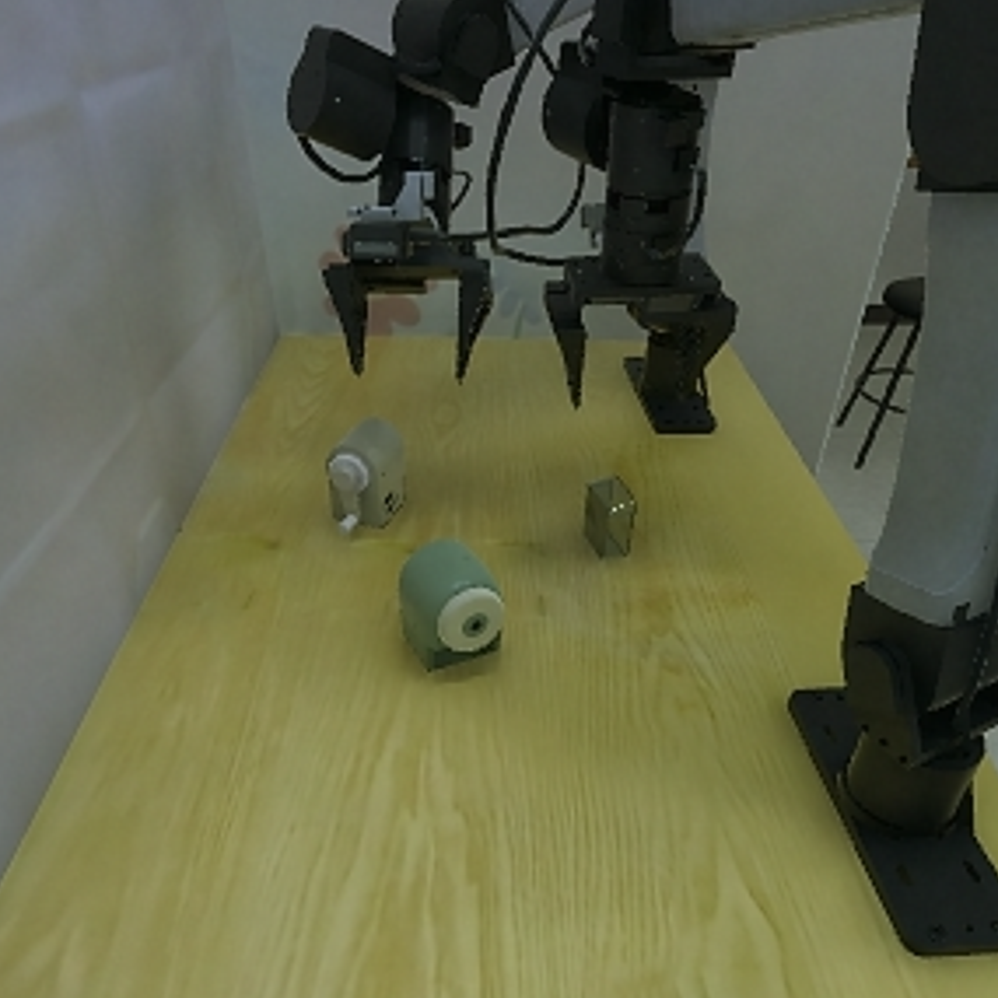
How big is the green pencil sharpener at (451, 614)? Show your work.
Actual span ≈ 9.4 cm
Opposite edges: (428, 543), (467, 661)
Span in pixels = sqrt((467 - 428)^2 + (661 - 543)^2) = 124 px
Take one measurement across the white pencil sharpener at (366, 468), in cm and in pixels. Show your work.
Actual span ≈ 9.4 cm
Opposite edges: (361, 420), (373, 528)
Span in pixels = sqrt((373 - 361)^2 + (528 - 420)^2) = 109 px
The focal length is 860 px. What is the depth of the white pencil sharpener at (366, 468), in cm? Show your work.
Depth = focal length * actual span / span in pixels = 860 * 9.4 / 109 = 74.2 cm
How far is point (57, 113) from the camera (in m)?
0.542
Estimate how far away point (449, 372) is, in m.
1.054
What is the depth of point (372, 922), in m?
0.462
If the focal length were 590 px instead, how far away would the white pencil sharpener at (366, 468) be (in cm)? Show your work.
Depth = focal length * actual span / span in pixels = 590 * 9.4 / 109 = 50.9 cm
